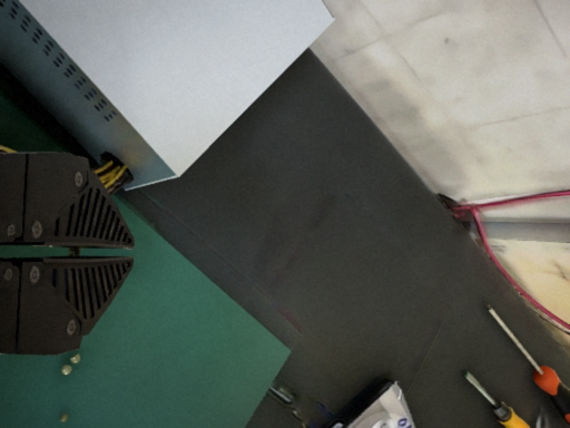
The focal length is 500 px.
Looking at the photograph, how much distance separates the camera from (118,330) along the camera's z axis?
0.28 m

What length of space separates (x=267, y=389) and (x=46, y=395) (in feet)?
0.46

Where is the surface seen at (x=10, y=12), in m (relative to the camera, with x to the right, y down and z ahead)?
(-0.114, -0.083, 0.206)

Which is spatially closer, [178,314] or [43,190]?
[43,190]

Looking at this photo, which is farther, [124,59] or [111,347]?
[111,347]

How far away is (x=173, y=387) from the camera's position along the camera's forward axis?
0.30 meters

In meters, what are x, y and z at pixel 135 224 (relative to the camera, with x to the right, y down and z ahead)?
(-0.087, 0.006, 0.290)

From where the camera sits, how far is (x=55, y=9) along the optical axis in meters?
0.20

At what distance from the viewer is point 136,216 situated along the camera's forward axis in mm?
291

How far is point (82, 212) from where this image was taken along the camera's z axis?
0.540 feet

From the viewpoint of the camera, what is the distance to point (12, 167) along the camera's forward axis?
0.420ft

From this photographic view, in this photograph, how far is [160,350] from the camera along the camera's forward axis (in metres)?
0.30

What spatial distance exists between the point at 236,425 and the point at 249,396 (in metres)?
0.02

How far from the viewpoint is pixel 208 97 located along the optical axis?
0.773ft

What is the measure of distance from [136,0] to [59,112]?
0.253ft

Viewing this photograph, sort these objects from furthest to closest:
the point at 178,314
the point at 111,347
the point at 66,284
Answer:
the point at 178,314
the point at 111,347
the point at 66,284

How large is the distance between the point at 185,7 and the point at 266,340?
214 mm
